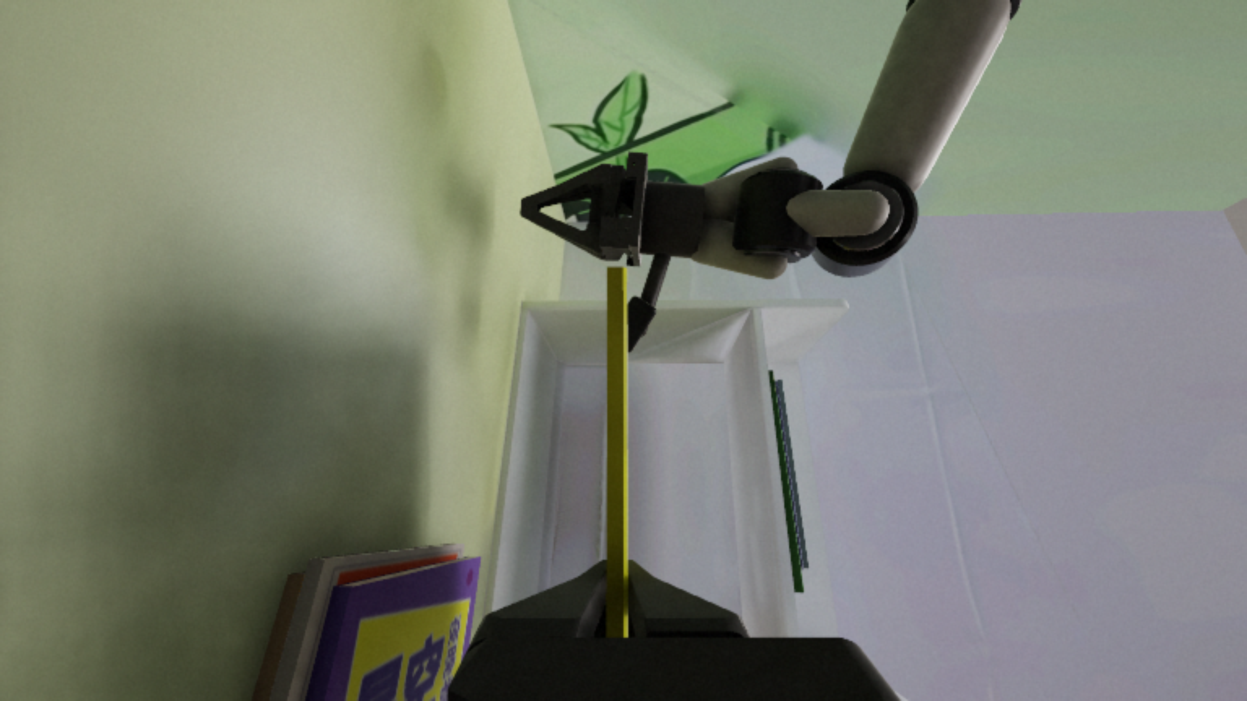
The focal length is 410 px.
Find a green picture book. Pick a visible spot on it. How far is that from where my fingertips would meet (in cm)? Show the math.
Where the fingertips would meet: at (617, 577), depth ≈ 14.7 cm
Green picture book: at (801, 588), depth ≈ 36.9 cm
Ahead = object depth − fingertip depth = 36.9 − 14.7 = 22.2 cm
Right of the fingertips ≈ 16.2 cm
Down from the fingertips ≈ 13.2 cm
Total distance = √(ahead² + right² + down²) = √(22.2² + 16.2² + 13.2²) = 30.5 cm
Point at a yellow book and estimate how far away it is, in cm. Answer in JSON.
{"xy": [616, 310], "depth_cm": 11.9}
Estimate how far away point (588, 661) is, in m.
0.068
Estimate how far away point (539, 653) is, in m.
0.069
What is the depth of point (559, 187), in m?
0.327
